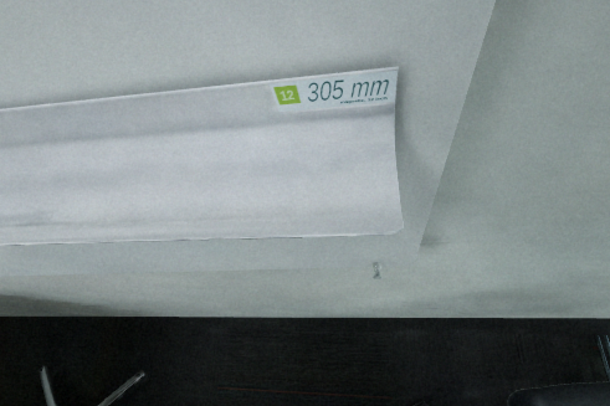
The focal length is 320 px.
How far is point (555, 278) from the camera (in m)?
0.551
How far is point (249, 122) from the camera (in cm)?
14.6
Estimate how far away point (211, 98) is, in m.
0.134
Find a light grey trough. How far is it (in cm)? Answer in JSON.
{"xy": [40, 193], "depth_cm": 16.7}
